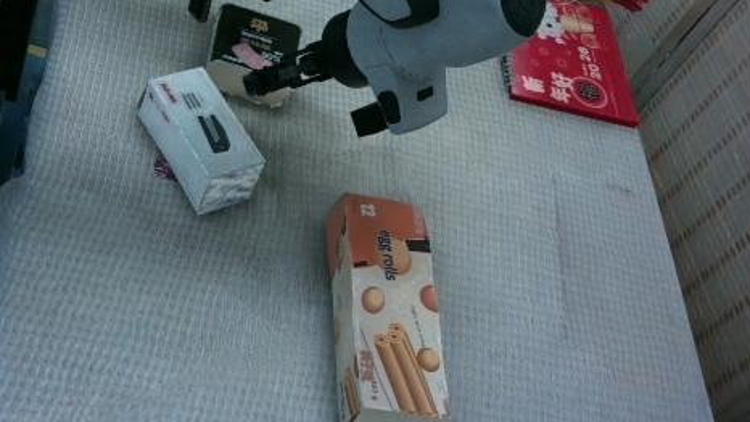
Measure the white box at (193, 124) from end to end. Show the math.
Real size ≈ 14.3 cm
Opposite edges: (164, 75), (239, 201)
Size in pixels = √((239 − 164)² + (201 − 75)²) = 147 px
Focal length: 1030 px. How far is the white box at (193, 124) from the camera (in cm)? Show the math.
Distance from the camera = focal length × real size ÷ size in pixels = 1030 × 14.3 ÷ 147 = 100.2 cm
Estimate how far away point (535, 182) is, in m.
1.19
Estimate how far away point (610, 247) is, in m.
1.16
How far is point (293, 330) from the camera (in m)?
0.96
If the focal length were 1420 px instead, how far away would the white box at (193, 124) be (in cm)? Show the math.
Distance from the camera = focal length × real size ÷ size in pixels = 1420 × 14.3 ÷ 147 = 138.1 cm
